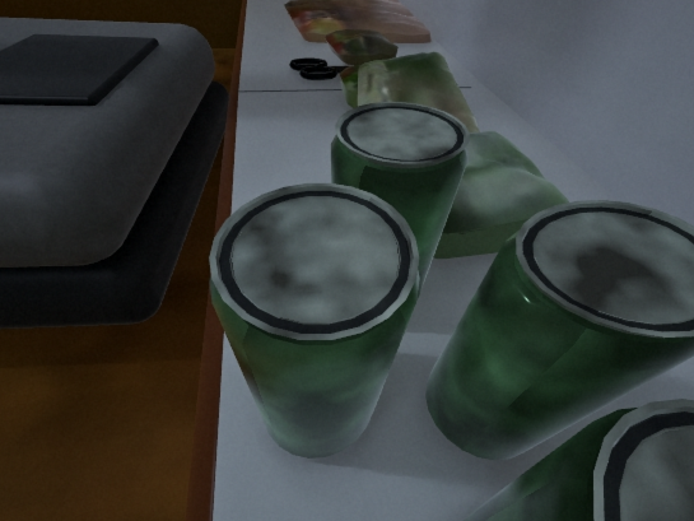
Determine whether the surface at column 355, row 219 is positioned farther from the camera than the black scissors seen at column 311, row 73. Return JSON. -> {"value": false}
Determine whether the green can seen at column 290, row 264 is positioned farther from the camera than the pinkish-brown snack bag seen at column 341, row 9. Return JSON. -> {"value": false}
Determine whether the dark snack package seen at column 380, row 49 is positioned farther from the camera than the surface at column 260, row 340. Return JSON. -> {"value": true}
